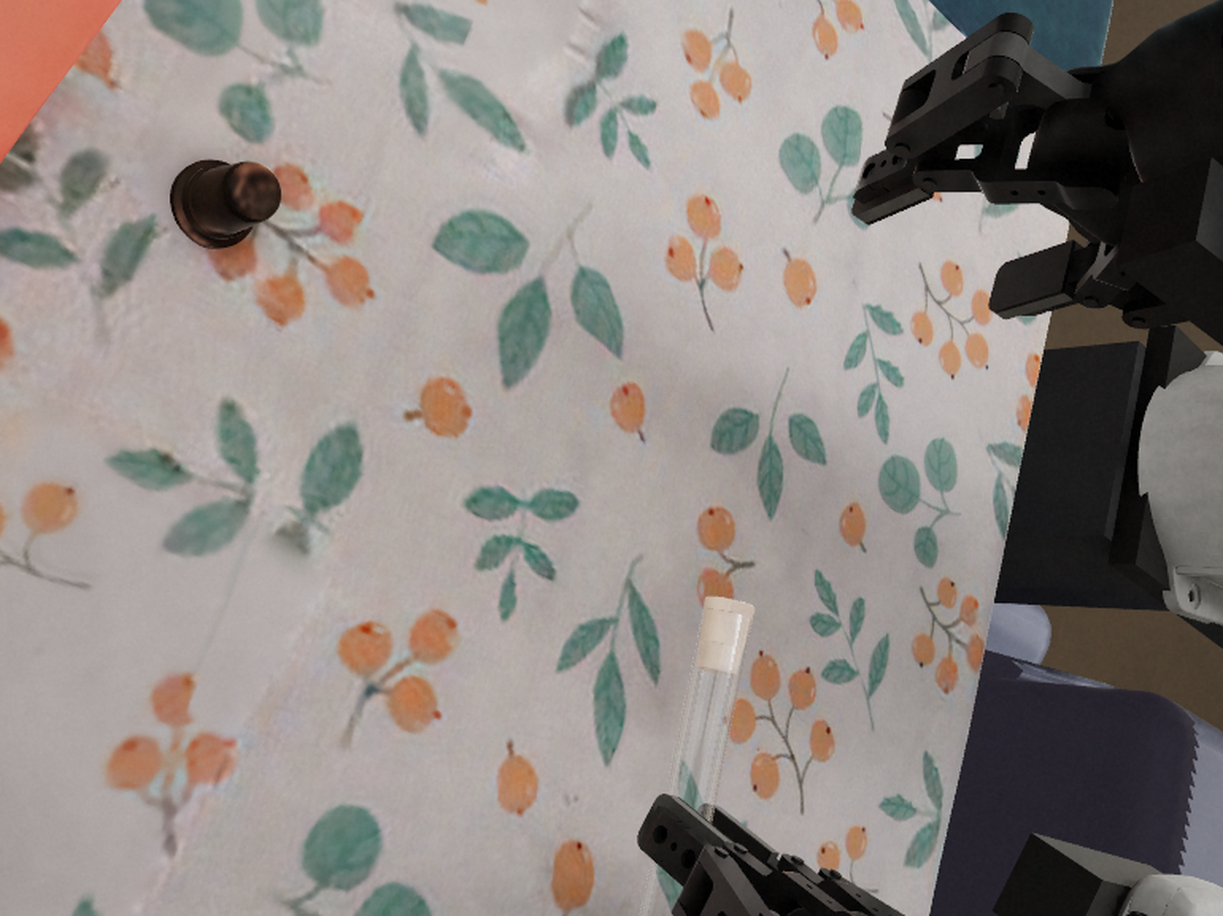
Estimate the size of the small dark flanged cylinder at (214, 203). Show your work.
Real size ≈ 4.0 cm
Edges: (170, 203), (279, 203)
Size in pixels = 279 - 170 = 109 px
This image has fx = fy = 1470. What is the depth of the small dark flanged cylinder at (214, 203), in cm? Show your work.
Distance from the camera = focal length × real size / size in pixels = 1470 × 4.0 / 109 = 53.9 cm
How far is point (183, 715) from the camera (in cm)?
50.4
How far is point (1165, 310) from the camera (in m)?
0.507
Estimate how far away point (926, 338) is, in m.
0.823
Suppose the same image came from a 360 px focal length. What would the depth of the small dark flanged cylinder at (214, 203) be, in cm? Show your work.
Distance from the camera = focal length × real size / size in pixels = 360 × 4.0 / 109 = 13.2 cm
